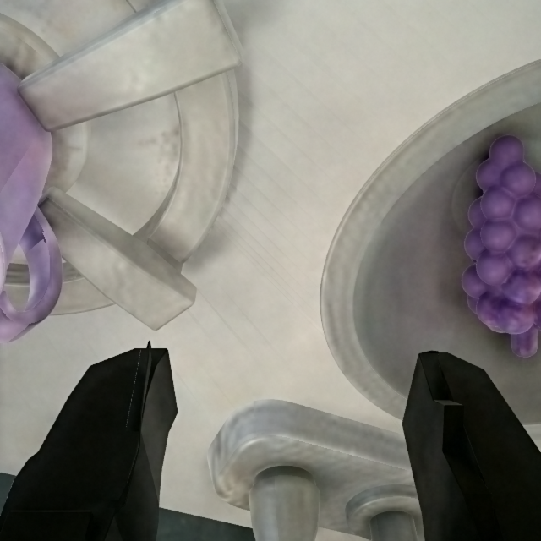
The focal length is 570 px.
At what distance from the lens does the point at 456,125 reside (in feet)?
0.497

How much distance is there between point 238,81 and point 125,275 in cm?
5.9

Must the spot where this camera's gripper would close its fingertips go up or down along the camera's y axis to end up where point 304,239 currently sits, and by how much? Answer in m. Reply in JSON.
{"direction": "up", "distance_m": 0.033}

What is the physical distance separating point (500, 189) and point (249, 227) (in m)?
0.096

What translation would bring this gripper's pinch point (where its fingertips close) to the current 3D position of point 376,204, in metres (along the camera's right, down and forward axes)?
(0.027, -0.043, 0.047)

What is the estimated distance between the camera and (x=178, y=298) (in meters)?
0.159

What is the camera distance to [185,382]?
217 mm

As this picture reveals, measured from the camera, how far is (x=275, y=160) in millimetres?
159

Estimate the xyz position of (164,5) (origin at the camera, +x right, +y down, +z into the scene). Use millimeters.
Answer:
(-21, -52, 112)

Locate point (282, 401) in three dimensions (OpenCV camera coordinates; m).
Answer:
(0.005, 0.051, 0.223)

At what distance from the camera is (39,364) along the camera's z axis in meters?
0.211

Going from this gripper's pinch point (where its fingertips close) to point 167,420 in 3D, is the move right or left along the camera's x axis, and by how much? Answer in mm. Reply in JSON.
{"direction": "left", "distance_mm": 25}

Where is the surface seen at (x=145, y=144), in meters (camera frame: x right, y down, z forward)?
(-0.034, -0.034, 0.155)

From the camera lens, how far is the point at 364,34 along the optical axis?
139 millimetres

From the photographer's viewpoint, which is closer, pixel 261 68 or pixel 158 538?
pixel 261 68

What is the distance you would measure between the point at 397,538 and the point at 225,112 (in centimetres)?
17.9

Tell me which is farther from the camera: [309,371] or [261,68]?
[309,371]

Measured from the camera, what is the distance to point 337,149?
15.7 cm

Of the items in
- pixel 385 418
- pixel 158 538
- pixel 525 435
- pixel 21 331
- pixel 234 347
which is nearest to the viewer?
pixel 525 435

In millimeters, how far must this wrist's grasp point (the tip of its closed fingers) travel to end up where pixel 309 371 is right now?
95

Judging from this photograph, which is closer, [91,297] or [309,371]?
[91,297]

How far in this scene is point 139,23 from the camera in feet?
0.372

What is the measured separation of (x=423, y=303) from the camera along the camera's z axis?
24.4cm

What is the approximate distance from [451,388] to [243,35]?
0.310 feet

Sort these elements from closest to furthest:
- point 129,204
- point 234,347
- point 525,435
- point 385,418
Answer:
point 525,435
point 129,204
point 234,347
point 385,418

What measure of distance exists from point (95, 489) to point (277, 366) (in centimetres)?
12.9

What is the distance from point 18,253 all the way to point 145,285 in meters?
0.051
